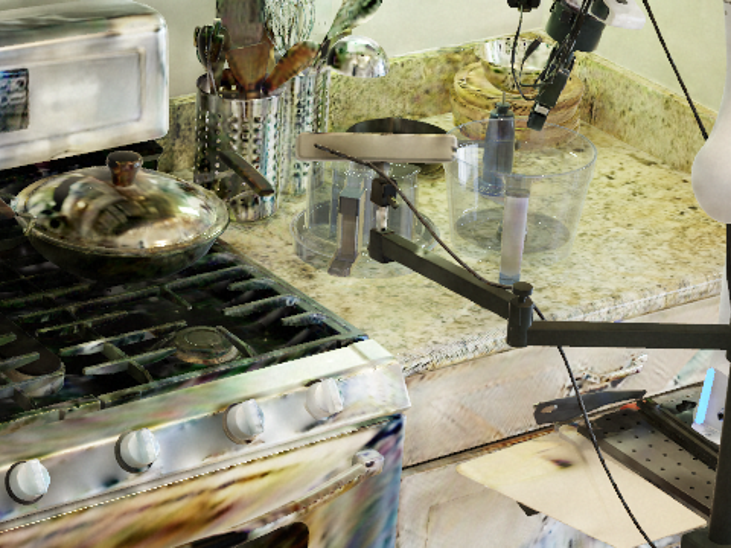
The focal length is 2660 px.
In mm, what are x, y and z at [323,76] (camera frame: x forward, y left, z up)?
(3648, 58, 271)

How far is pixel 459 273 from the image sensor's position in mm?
2841

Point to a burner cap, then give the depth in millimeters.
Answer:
(204, 338), 3273 millimeters

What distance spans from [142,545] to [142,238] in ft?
1.369

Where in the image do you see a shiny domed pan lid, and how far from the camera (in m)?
[156,210], 3.307 m

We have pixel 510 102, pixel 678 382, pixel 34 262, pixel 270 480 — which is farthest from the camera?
pixel 510 102

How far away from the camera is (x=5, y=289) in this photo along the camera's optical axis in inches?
130.10

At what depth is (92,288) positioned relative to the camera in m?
3.328

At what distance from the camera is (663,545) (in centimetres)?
373.1

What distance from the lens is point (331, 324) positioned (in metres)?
3.281

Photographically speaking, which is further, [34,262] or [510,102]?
[510,102]

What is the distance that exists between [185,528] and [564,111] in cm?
109.2

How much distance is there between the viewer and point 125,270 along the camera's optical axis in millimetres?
3274

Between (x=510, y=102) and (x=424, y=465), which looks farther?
(x=510, y=102)

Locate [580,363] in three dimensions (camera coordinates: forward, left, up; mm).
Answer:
(3478, -282, -116)

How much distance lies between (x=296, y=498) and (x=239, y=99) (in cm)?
72.4

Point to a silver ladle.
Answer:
[375,63]

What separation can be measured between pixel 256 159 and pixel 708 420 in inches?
31.72

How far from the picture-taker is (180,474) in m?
3.063

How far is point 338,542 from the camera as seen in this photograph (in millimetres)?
3245

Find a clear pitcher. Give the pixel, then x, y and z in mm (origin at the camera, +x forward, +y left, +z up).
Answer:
[536,178], at (3443, -222, 123)
